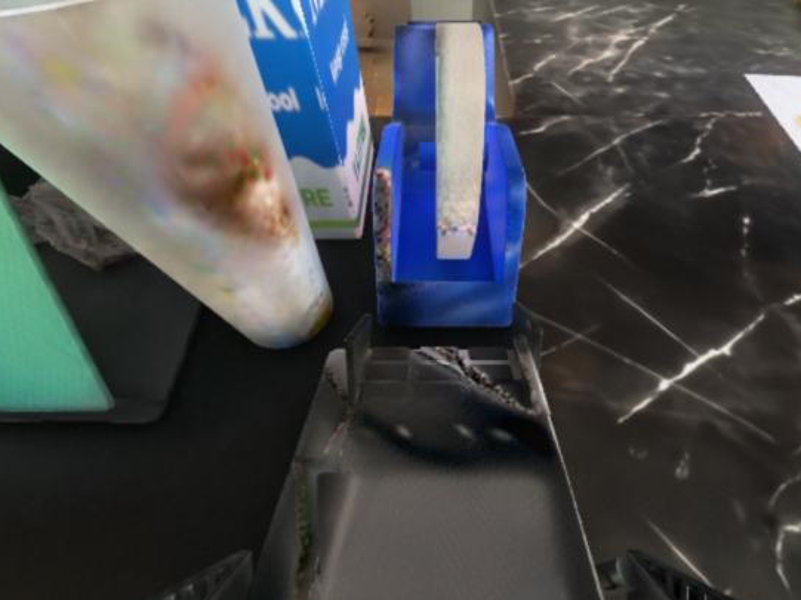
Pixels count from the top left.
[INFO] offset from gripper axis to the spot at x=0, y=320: left: 15.1 centimeters, up: 7.4 centimeters
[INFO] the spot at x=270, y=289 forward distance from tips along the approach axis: 1.8 centimeters
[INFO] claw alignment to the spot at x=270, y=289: left: 6.4 centimeters, up: 8.6 centimeters
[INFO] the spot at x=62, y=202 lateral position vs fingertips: left: 17.9 centimeters
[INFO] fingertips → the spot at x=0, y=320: 16.8 centimeters
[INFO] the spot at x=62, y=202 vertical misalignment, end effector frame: up: 13.2 centimeters
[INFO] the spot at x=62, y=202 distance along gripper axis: 5.0 centimeters
